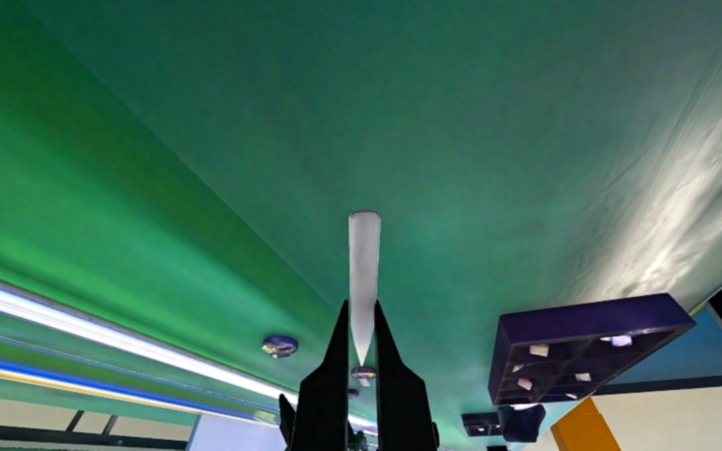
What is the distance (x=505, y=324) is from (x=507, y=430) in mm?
569

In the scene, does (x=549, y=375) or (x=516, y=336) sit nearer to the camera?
(x=516, y=336)

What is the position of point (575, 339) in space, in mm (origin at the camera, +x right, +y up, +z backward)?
(196, -104, -227)

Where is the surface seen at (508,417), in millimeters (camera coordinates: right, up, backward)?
(359, -470, -609)

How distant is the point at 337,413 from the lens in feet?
0.206

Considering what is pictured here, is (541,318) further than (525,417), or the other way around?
(525,417)

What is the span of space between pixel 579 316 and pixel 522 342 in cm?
5.8

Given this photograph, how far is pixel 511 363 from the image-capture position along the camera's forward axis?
27.7 centimetres

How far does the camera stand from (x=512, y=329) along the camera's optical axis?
241 millimetres

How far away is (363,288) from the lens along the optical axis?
89 millimetres

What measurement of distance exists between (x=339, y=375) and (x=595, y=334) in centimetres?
26.4

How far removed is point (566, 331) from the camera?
22.7 centimetres

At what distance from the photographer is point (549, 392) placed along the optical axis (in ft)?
1.314

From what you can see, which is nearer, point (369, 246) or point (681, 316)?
point (369, 246)

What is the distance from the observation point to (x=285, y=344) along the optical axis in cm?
29.6

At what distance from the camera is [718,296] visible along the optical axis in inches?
12.80
